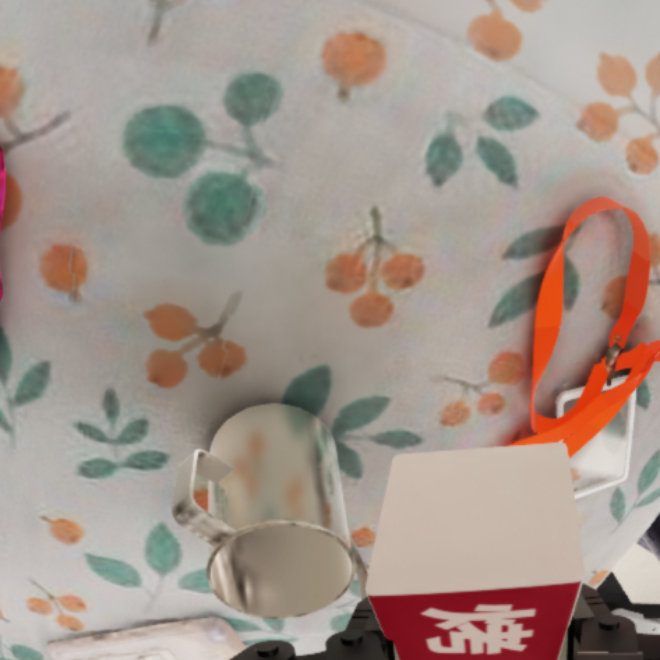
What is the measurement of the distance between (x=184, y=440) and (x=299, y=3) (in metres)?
0.215

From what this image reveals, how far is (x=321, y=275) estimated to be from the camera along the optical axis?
23.9 centimetres

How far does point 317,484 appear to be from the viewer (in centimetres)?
21.7

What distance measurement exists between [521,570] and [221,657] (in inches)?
13.72

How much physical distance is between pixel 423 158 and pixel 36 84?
0.568ft

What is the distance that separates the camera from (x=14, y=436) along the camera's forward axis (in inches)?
9.94

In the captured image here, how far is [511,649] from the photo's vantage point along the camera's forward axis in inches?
3.85

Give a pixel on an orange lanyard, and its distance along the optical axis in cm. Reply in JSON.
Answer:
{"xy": [579, 430], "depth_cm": 28.1}

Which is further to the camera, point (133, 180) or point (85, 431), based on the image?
point (85, 431)

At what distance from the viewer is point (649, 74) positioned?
0.666 feet

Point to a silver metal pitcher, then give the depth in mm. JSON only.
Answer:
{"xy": [274, 451], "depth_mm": 227}

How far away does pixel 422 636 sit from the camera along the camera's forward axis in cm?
9.9

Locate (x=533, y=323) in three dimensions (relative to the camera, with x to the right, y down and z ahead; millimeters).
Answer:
(107, -6, 260)

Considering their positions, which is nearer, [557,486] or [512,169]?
[557,486]

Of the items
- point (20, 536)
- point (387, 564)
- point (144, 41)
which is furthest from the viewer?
point (20, 536)

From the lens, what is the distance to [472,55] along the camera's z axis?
7.88 inches

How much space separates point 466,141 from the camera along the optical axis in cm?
21.7

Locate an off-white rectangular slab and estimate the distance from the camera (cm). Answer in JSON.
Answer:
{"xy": [177, 657], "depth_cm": 33.5}

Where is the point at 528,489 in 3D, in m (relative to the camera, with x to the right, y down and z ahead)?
(0.045, 0.036, 0.107)

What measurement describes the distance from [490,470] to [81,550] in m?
0.289
